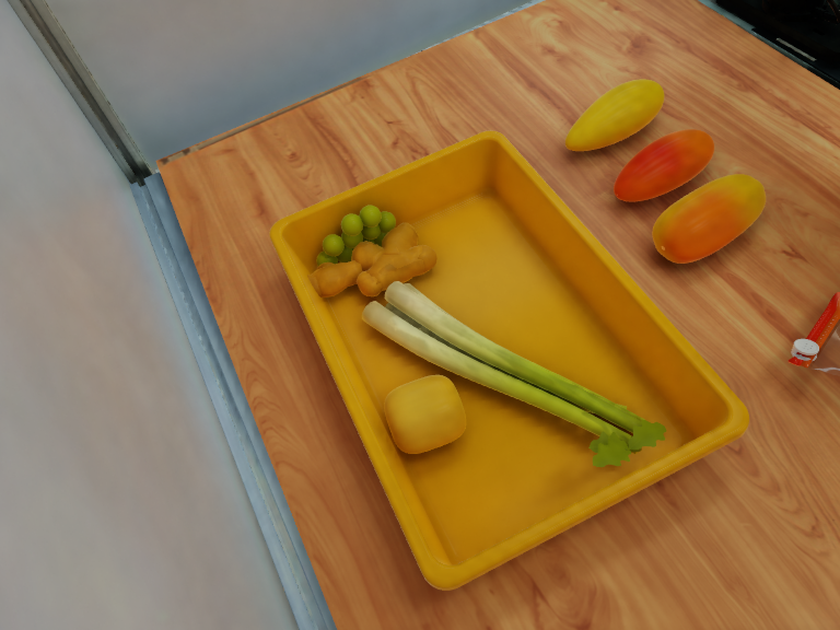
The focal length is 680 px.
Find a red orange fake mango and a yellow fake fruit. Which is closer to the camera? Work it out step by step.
Red orange fake mango: at (692, 151), depth ≈ 66.0 cm
Yellow fake fruit: at (431, 427), depth ≈ 52.7 cm
Depths: 52.7 < 66.0
Answer: yellow fake fruit
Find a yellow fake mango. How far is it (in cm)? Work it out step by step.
Location: (614, 114)
Endpoints: (567, 148), (660, 86)
Apparent size = sqrt((660 - 567)^2 + (148 - 86)^2) = 112 px
Actual size ≈ 11.9 cm
Distance from the camera = focal length * actual size / apparent size = 680 * 11.9 / 112 = 72.2 cm
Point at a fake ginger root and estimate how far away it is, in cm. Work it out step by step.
Location: (368, 271)
Endpoints: (361, 241), (383, 290)
Apparent size = sqrt((383 - 361)^2 + (290 - 241)^2) = 54 px
Actual size ≈ 5.4 cm
Distance from the camera = focal length * actual size / apparent size = 680 * 5.4 / 54 = 68.0 cm
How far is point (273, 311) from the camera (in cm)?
67.9
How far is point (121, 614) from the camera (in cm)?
25.9
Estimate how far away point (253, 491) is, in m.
0.589
